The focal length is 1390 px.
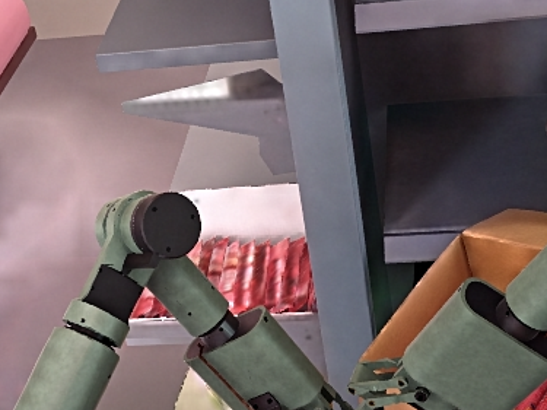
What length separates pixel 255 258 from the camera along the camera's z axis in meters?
1.713

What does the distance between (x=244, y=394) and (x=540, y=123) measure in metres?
0.627

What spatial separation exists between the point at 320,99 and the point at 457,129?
357mm

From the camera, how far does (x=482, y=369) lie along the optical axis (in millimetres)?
1095

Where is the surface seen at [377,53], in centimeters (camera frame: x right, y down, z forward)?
(13.1, -19.2, 177.7)

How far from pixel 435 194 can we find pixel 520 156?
0.395 ft

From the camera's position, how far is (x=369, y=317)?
158.5 cm

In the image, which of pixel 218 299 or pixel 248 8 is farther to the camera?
pixel 248 8

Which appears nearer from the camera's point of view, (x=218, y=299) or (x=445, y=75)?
(x=218, y=299)

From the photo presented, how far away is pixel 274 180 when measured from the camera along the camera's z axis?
1.898 metres

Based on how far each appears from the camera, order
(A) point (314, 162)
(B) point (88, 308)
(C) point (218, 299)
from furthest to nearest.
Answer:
(A) point (314, 162) → (C) point (218, 299) → (B) point (88, 308)

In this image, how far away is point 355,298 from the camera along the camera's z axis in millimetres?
1571

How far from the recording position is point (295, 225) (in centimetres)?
175.0

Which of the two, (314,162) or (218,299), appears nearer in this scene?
(218,299)

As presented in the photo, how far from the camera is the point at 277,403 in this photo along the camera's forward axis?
4.186ft

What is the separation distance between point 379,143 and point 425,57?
14.2 cm

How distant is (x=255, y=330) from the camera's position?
4.070 feet

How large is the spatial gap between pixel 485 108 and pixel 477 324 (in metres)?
0.742

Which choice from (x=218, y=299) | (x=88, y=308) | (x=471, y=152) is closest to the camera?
(x=88, y=308)

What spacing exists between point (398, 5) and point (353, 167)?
0.184 m

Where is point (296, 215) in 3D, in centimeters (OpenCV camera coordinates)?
(2.9, 1.3, 174.3)

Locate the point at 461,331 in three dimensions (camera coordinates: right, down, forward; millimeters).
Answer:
(146, 99, 1079)

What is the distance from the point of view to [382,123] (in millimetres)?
1836
